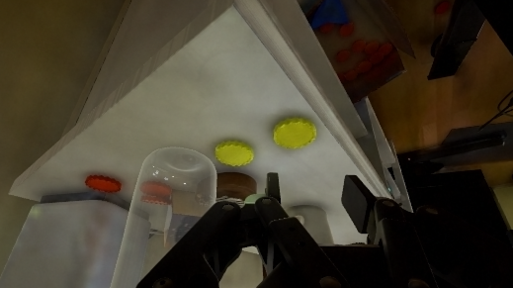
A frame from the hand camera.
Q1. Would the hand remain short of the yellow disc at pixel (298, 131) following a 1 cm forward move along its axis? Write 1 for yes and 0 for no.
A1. 1

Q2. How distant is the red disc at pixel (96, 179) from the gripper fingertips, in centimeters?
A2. ~21.3 cm

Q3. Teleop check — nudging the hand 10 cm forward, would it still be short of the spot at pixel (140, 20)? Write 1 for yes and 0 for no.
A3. 1

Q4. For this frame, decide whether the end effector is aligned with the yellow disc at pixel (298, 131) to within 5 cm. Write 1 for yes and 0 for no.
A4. 1

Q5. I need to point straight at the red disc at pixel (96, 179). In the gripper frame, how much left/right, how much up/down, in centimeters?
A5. 19.8 cm to the left; 2.6 cm down

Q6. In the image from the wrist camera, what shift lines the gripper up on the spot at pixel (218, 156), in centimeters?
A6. 7.0 cm to the left; 0.6 cm up

